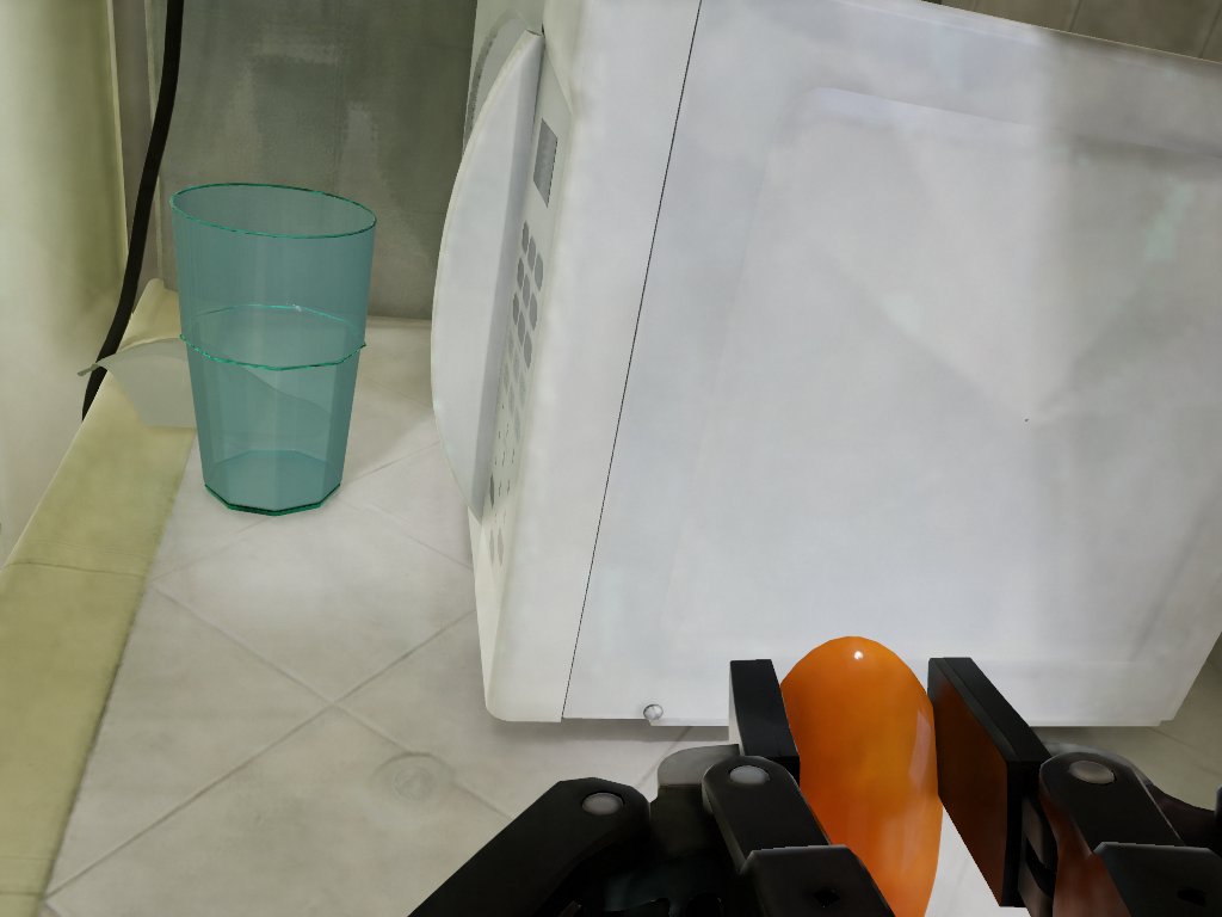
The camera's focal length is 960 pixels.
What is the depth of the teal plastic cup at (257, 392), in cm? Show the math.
Real span ≈ 15.8 cm
Endpoints: (247, 512), (275, 185)
Apparent span = √((275 − 247)² + (512 − 185)²) = 328 px
Distance from the camera = focal length × real span / apparent span = 960 × 15.8 / 328 = 46.2 cm
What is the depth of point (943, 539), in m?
0.329
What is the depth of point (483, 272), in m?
0.339
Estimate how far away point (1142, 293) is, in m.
0.298
